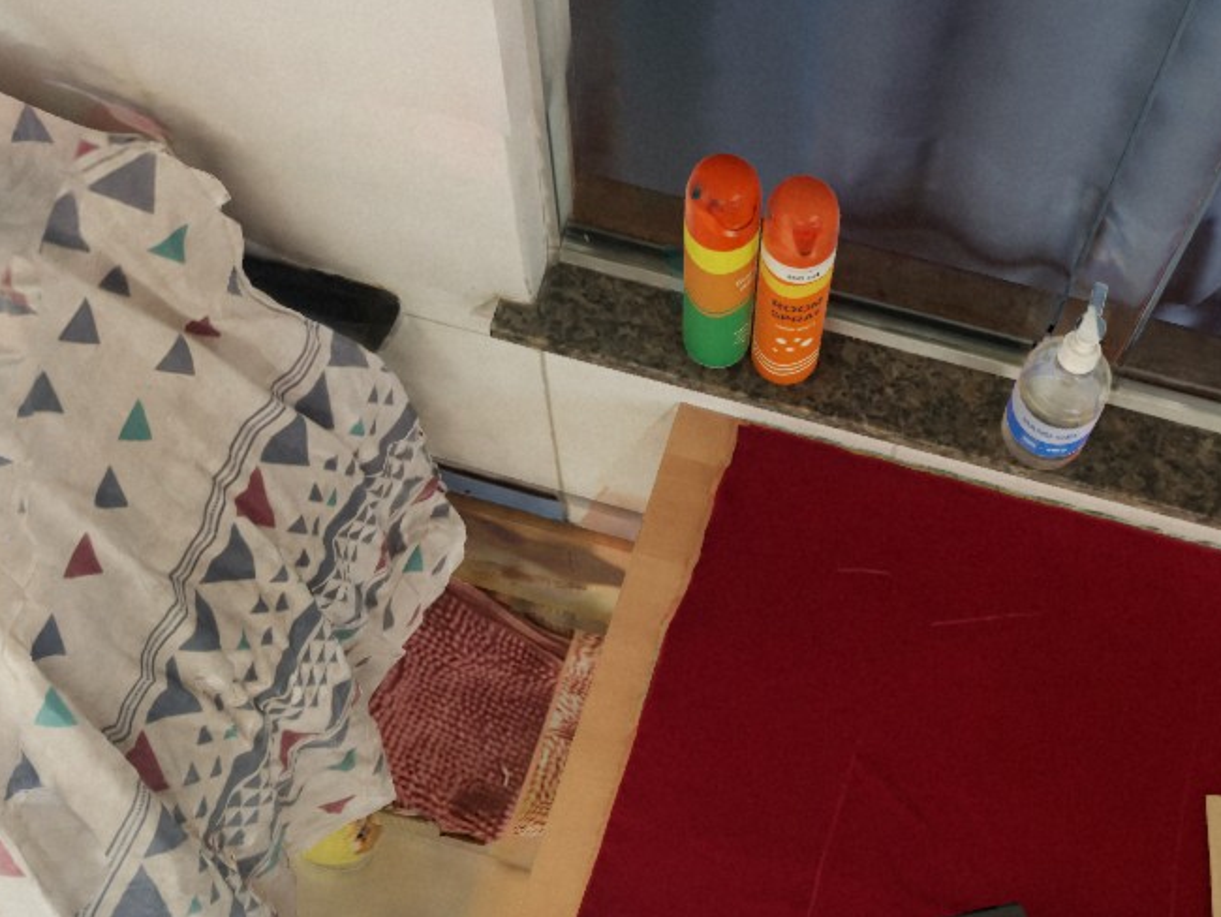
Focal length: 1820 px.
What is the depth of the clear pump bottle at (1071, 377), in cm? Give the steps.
Actual size ≈ 6.7 cm
Opposite edges: (1027, 355), (1108, 395)
Size in the image = sqrt((1108 - 1027)^2 + (395 - 355)^2) = 90 px
Depth = focal length * actual size / size in the image = 1820 * 6.7 / 90 = 135.5 cm
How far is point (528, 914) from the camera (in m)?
1.45
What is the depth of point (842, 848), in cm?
146.8
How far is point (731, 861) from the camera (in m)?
1.46
